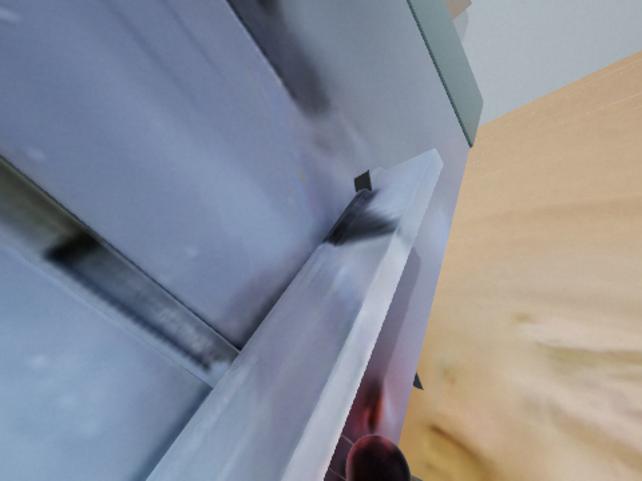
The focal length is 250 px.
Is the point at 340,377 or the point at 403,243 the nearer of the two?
the point at 340,377

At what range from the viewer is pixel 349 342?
7.1cm

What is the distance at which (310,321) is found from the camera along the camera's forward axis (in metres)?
0.09

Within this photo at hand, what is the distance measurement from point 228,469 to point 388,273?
69 millimetres

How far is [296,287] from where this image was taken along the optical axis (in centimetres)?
10.8

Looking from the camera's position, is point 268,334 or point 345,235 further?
point 345,235

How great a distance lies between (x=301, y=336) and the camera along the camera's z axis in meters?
0.09

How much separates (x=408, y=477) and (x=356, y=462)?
19 mm

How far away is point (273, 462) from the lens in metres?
0.06

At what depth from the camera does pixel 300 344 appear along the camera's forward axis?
8.2 centimetres

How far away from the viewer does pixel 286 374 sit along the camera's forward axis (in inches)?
2.93

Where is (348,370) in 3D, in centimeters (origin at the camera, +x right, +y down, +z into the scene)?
(0.7, 3.5, 6.8)

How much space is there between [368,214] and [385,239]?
34 millimetres

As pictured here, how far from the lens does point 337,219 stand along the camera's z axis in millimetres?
141

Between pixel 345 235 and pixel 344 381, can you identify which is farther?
pixel 345 235

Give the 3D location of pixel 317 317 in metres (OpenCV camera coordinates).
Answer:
(-0.001, 0.026, 0.087)

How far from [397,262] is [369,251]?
0.01 metres
